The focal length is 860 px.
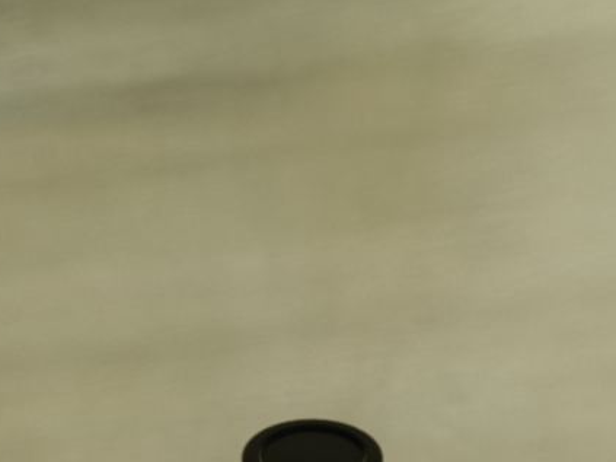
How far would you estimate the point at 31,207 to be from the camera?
0.19 metres

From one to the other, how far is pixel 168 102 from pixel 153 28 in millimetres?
15

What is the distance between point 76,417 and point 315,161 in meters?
0.09

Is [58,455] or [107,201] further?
[58,455]

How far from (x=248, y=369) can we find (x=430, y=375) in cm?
4.2

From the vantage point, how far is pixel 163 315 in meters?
0.20

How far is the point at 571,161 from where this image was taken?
0.18m

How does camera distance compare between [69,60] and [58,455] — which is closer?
[69,60]

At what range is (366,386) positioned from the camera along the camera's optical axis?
0.657ft

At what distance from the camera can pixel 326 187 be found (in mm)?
185

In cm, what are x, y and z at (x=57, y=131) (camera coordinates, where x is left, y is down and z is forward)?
(5.3, -2.1, 18.7)

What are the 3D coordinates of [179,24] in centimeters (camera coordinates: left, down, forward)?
(2.6, -4.2, 17.7)

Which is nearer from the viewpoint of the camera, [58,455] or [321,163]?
[321,163]

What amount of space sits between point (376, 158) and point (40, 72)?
2.87 inches

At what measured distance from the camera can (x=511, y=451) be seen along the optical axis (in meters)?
0.20

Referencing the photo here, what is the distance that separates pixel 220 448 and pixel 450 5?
116mm

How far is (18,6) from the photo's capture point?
7.03 inches

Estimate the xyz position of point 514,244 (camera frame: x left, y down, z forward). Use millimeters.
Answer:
(-45, 3, 186)

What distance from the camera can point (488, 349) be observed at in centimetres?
19.5

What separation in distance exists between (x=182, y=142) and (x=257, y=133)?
16 millimetres

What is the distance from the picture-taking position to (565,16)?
0.17m
